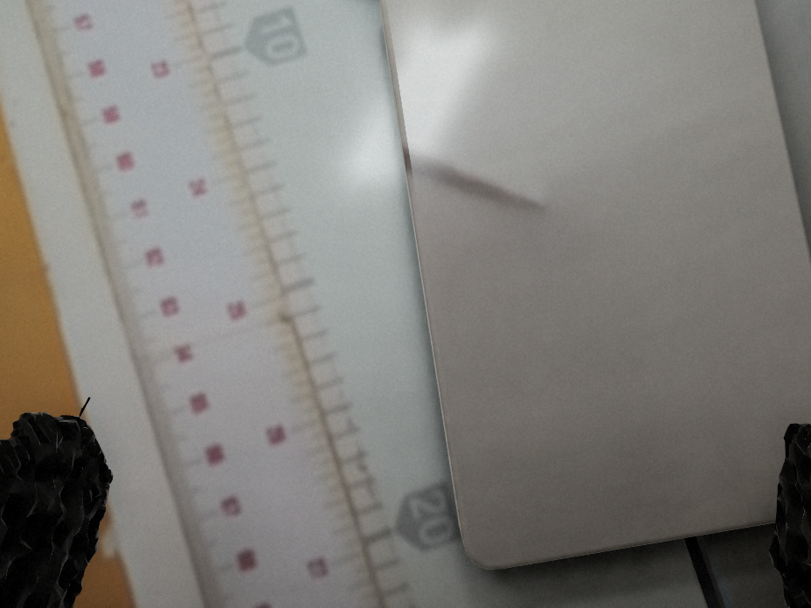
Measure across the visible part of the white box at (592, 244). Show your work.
Physical size: about 7.0 cm
Opposite edges: (420, 271), (801, 213)
Apparent size = sqrt((801 - 420)^2 + (271 - 213)^2) = 385 px
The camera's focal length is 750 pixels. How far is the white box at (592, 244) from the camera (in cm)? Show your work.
Depth = focal length * physical size / apparent size = 750 * 7.0 / 385 = 13.6 cm
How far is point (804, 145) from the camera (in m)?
0.153
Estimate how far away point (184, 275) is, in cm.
14.5
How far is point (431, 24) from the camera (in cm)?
13.8
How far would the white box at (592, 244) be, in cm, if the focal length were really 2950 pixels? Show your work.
Depth = focal length * physical size / apparent size = 2950 * 7.0 / 385 = 53.6 cm
